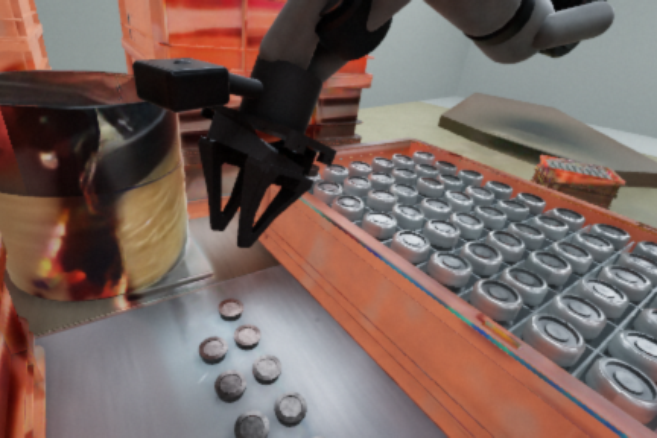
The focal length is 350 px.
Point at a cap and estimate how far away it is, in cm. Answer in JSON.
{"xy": [294, 415], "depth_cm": 25.2}
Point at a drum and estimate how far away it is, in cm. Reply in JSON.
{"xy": [116, 201], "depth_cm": 30.6}
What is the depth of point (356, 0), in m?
0.227
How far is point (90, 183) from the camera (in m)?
0.290
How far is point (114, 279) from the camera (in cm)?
33.8
